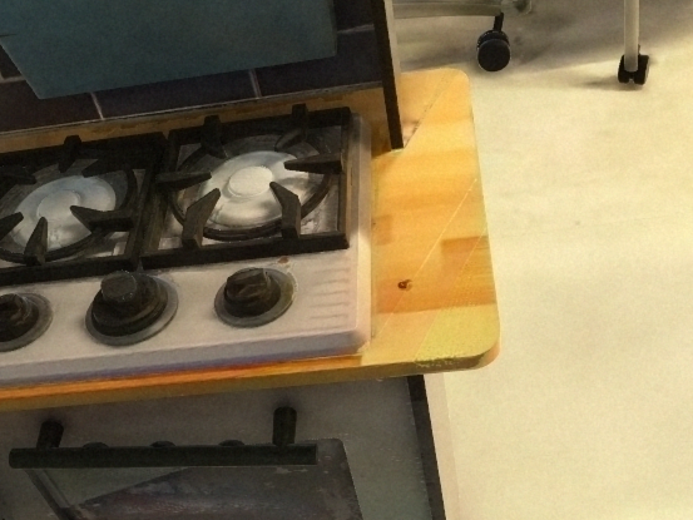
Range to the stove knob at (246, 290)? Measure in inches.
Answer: roughly 21.9 in
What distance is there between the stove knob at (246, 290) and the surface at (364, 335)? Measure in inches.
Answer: roughly 3.0 in
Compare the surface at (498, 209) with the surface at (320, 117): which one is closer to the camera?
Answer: the surface at (320, 117)
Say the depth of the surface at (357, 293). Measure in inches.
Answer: roughly 22.2 in
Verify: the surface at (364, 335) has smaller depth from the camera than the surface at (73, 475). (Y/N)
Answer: Y
